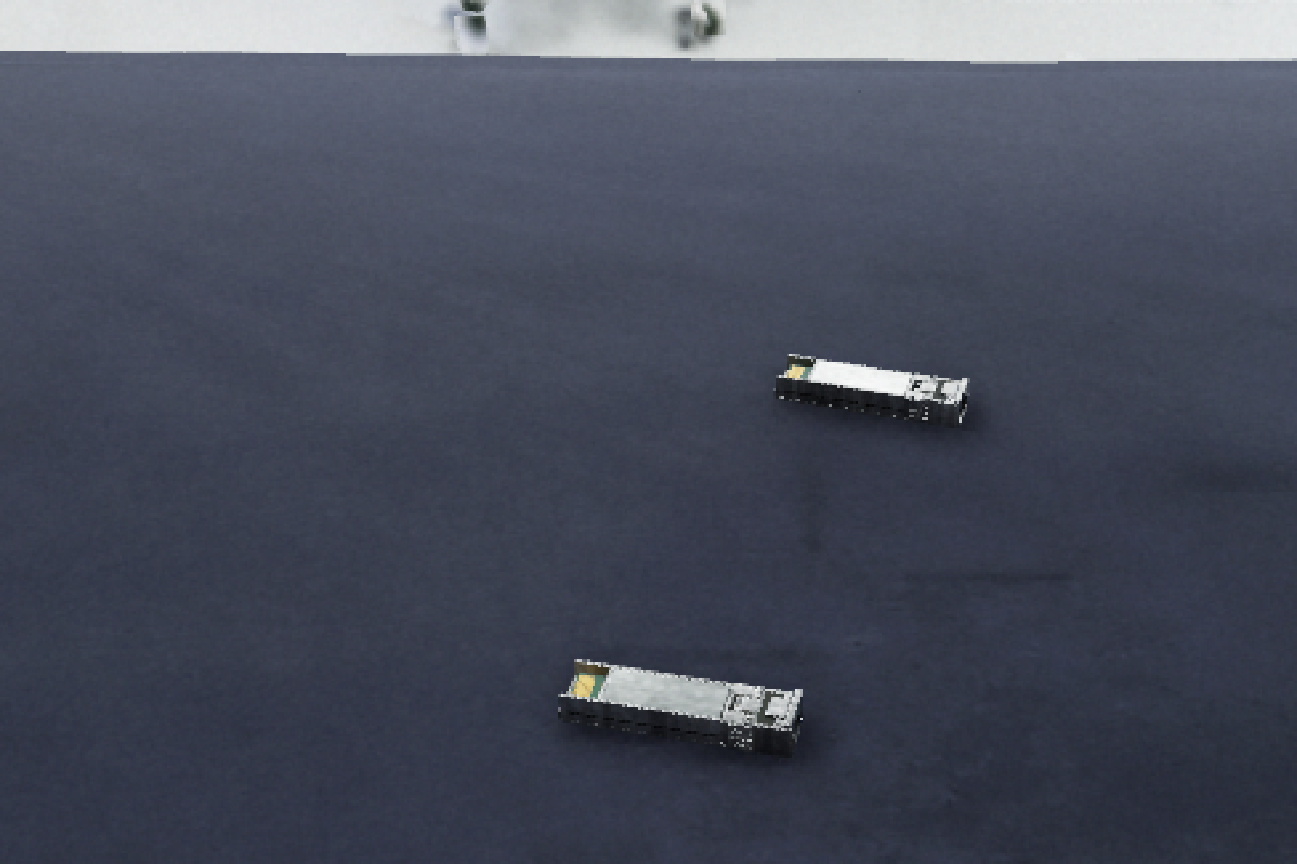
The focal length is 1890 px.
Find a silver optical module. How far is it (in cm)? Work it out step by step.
Location: (639, 713)
Endpoints: (566, 692), (802, 724)
Apparent size = √((802 − 566)² + (724 − 692)²) = 238 px
Real size ≈ 5.7 cm
Depth = focal length × real size ÷ apparent size = 1890 × 5.7 ÷ 238 = 45.3 cm
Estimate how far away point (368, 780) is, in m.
0.433
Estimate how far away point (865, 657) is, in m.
0.471
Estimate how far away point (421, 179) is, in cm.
69.8
